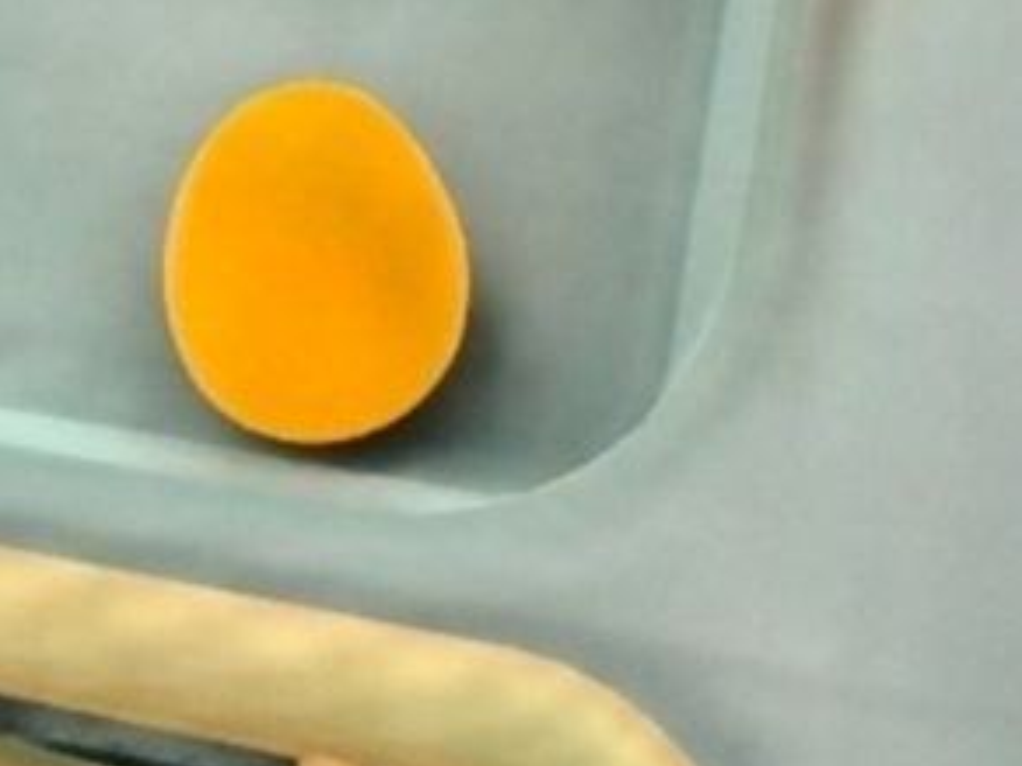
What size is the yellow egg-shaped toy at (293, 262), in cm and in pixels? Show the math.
Real span: about 3.0 cm
Edge pixels: (164, 262), (464, 262)
Span in pixels = 464 - 164 = 300 px
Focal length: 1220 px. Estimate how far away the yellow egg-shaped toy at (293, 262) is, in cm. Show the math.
Depth = focal length * real span / span in pixels = 1220 * 3.0 / 300 = 12.2 cm
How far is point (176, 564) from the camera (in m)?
0.080
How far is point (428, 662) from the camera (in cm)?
6.9
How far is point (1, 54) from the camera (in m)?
0.153
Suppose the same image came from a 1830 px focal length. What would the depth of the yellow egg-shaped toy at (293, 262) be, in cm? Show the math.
Depth = focal length * real span / span in pixels = 1830 * 3.0 / 300 = 18.3 cm
